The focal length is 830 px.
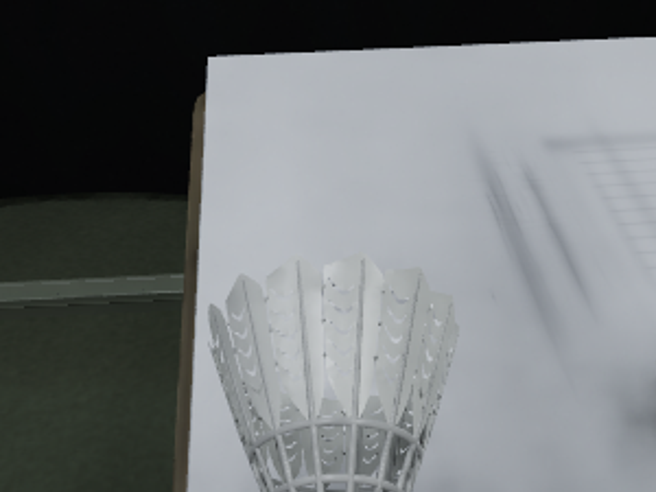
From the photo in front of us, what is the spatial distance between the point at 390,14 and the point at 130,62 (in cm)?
47.3

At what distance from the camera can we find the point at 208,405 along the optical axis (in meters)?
0.266

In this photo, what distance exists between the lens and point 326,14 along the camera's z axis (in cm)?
138.8

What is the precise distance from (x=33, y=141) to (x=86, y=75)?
0.579 ft

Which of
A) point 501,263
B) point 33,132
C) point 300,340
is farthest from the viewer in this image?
point 33,132

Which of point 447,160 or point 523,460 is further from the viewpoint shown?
point 447,160

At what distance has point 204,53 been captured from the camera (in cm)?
146.9

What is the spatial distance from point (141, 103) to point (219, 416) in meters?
1.352

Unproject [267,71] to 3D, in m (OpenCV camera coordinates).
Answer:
(-0.034, -0.097, 0.471)

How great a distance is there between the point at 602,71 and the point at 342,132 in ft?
0.528

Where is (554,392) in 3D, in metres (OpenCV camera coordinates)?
(0.075, 0.049, 0.269)

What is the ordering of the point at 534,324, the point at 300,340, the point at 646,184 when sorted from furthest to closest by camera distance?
the point at 646,184
the point at 534,324
the point at 300,340

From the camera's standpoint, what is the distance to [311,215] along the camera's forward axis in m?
0.354

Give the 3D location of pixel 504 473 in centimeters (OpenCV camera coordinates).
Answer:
(5.3, 6.8, 24.3)

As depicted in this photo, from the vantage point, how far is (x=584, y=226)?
34.6 cm

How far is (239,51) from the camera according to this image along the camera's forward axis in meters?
1.453

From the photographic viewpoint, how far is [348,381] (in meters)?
0.164

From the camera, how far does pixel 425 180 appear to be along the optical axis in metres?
0.376

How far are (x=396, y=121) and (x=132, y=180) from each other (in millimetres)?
1288

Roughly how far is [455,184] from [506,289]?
75 millimetres

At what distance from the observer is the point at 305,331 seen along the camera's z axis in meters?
0.168

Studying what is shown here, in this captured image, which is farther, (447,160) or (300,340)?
(447,160)
